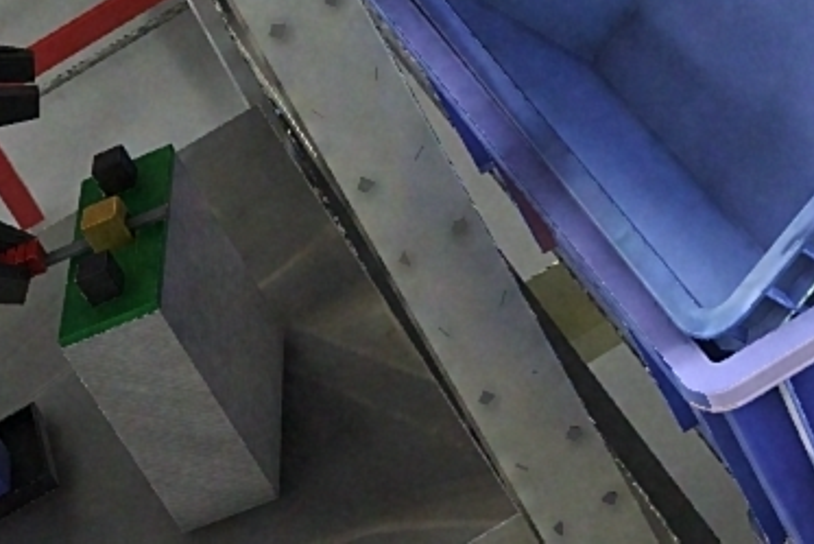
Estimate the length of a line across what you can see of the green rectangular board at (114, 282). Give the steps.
Physical span ≈ 4.6 cm
Edges: (102, 251), (130, 320)
Span in pixels = √((130 − 102)² + (320 − 251)²) = 74 px
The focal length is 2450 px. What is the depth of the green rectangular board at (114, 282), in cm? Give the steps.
Distance = focal length × physical span ÷ span in pixels = 2450 × 4.6 ÷ 74 = 152.3 cm
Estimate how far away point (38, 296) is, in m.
1.832
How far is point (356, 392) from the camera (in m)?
1.537
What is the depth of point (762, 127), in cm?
141.5
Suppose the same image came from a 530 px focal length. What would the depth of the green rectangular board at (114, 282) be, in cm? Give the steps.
Distance = focal length × physical span ÷ span in pixels = 530 × 4.6 ÷ 74 = 32.9 cm
